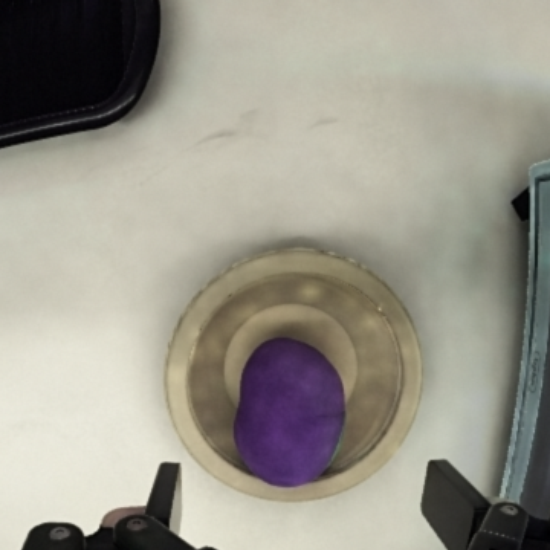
**From the camera, how far is the purple eggplant at (297, 420)?**
around 9.7 in

**Length of the straight line joining the purple eggplant at (297, 420) and the spot at (346, 274)?**
around 3.5 in

**Work out how far the spot at (431, 494) is from the camera's viewpoint.**
around 5.8 in

**Let me know whether the spot at (456, 323) is farther from the camera than 30 in.**
nope

**how far the spot at (486, 11) from the spot at (280, 385)**
around 12.6 in

**Let me know the depth of the spot at (8, 52).**
around 11.5 in

